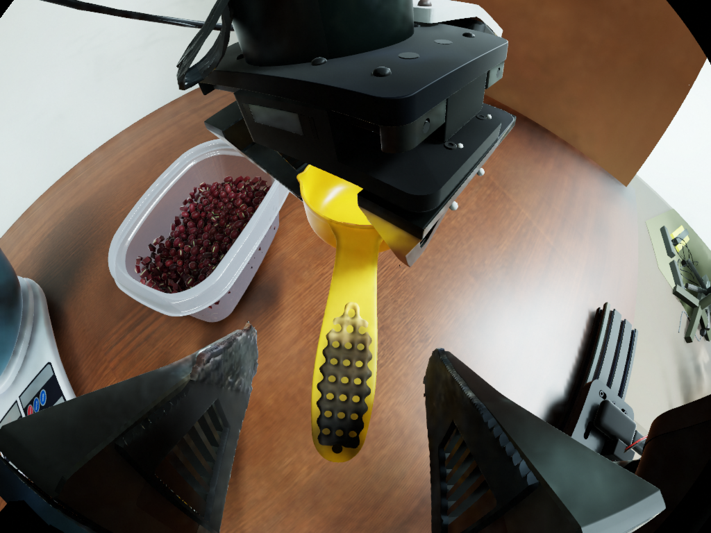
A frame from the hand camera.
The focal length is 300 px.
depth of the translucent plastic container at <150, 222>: 20.7 centimeters.
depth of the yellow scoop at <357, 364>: 10.0 centimeters.
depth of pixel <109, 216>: 28.2 centimeters.
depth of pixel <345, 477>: 17.3 centimeters.
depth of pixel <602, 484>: 2.6 centimeters.
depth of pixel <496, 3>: 35.0 centimeters.
